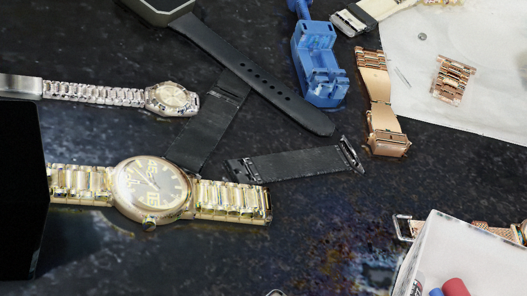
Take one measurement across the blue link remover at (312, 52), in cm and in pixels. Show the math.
Physical size ≈ 2.9 cm
Edges: (292, 58), (332, 47)
Size in the image = √((332 − 292)² + (58 − 47)²) = 41 px
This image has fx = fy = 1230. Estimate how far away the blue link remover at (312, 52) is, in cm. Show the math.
Distance = focal length × physical size / size in the image = 1230 × 2.9 / 41 = 87.0 cm
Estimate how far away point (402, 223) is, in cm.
76.6
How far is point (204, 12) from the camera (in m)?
0.860
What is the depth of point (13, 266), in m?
0.647
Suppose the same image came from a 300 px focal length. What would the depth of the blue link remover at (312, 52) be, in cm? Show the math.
Distance = focal length × physical size / size in the image = 300 × 2.9 / 41 = 21.2 cm
